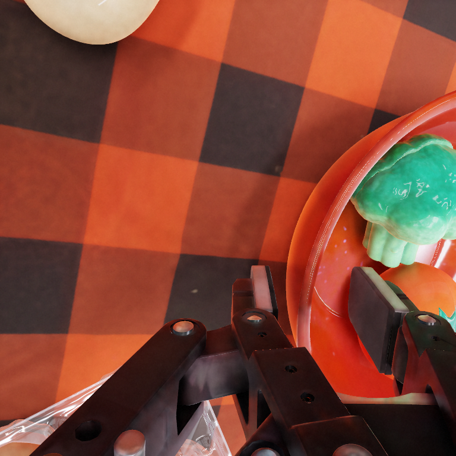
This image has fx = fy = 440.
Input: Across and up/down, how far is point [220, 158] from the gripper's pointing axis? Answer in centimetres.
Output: Go 3.4 centimetres left and 4.5 centimetres up.
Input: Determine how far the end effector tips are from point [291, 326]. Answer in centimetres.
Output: The gap is 2.3 centimetres.
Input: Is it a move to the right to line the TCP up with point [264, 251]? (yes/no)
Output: no
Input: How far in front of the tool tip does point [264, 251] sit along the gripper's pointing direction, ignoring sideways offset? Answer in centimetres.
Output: I'd say 4.2 centimetres.
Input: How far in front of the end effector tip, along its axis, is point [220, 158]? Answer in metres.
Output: Roughly 0.034 metres ahead of the tips.
